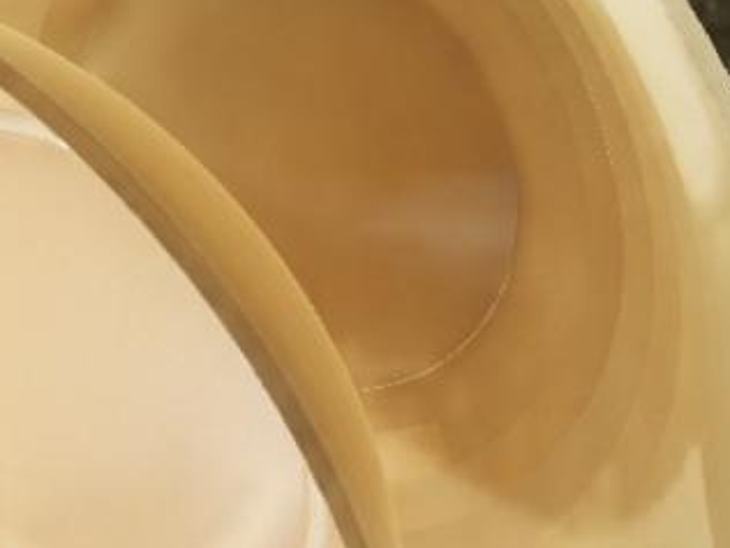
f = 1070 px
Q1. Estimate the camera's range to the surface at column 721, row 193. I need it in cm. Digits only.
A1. 7.5

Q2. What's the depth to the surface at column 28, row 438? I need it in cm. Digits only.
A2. 14.5

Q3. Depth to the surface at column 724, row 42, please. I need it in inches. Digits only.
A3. 5.6

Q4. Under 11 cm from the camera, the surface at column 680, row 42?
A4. yes

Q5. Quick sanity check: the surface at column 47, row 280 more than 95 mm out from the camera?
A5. yes

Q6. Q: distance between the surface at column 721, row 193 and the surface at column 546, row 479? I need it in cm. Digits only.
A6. 8.4

